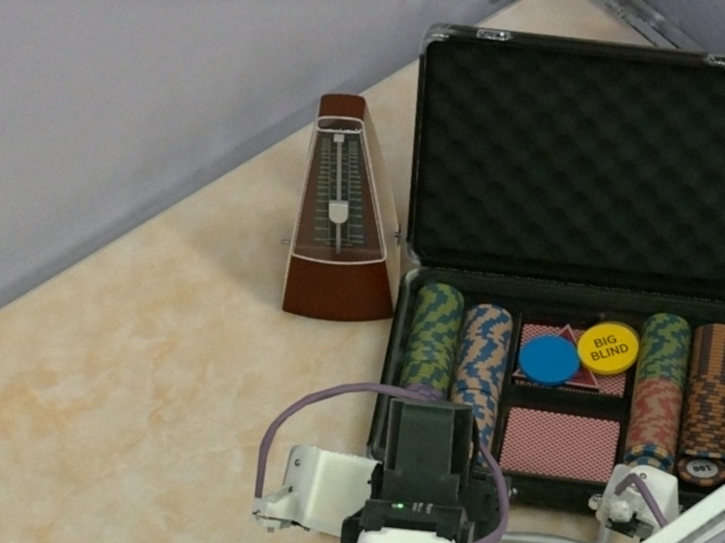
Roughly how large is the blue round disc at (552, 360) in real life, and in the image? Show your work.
Actual size ≈ 4.9 cm
Opposite edges: (518, 360), (579, 360)
Size in the image = 579 − 518 = 61 px
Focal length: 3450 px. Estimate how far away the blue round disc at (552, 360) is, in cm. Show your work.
Depth = focal length × actual size / size in the image = 3450 × 4.9 / 61 = 277.1 cm
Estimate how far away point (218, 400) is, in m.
2.820
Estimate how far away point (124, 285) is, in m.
2.902
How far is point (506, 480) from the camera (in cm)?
248.3
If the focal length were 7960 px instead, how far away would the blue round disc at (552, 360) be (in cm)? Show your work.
Depth = focal length × actual size / size in the image = 7960 × 4.9 / 61 = 639.4 cm
